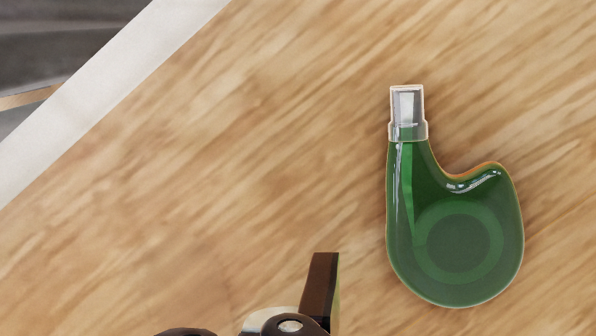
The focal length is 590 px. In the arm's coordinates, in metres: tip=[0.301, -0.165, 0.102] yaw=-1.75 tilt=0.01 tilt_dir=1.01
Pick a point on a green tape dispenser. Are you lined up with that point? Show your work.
Green tape dispenser: pixel (462, 231)
Spot straight below the gripper: (450, 223)
Offset right in the picture ≈ 0.005 m
Offset up in the picture ≈ -0.003 m
Picture right, in the arm's axes = (cos(yaw), sin(yaw)) = (cos(-1.75), sin(-1.75)) = (-0.178, -0.984)
Picture up, in the arm's axes = (-sin(yaw), cos(yaw)) = (0.984, -0.178)
Move = offset right × picture right + offset up × picture up = 0.005 × (-0.178, -0.984) + (-0.003) × (0.984, -0.178) = (-0.004, -0.004) m
Goal = tip + move = (0.301, -0.165) + (-0.004, -0.004) = (0.297, -0.169) m
Length of the move = √((-0.004)² + (-0.004)²) = 0.006 m
Lined up (within 0.02 m)? 0.006 < 0.02, so yes
